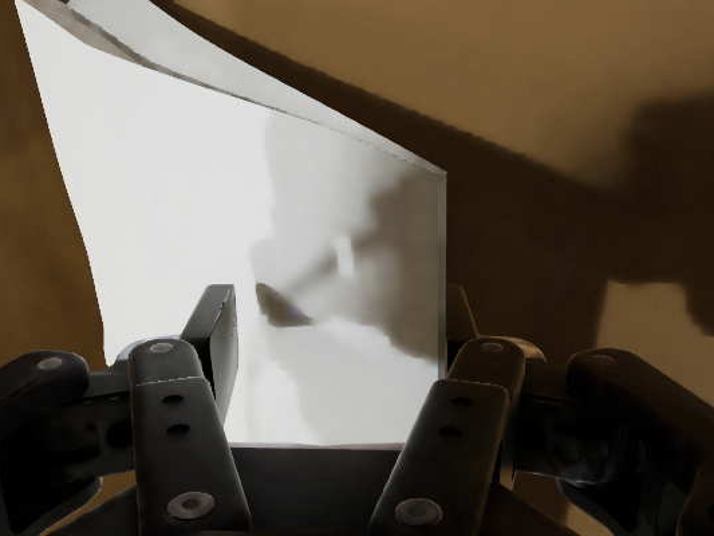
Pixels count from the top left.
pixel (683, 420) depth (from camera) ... 11.2 cm
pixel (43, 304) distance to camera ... 49.5 cm
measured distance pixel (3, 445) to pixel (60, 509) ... 1.5 cm
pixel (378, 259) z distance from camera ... 14.1 cm
